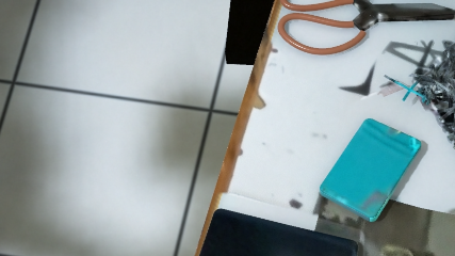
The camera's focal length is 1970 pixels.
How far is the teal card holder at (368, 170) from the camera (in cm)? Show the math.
True size: about 7.0 cm
Edges: (344, 151), (398, 185)
Apparent size = sqrt((398 - 344)^2 + (185 - 151)^2) = 64 px
Depth = focal length * true size / apparent size = 1970 * 7.0 / 64 = 215.5 cm
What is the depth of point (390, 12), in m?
2.178
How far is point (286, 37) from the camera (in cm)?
216.6
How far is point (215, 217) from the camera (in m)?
2.054
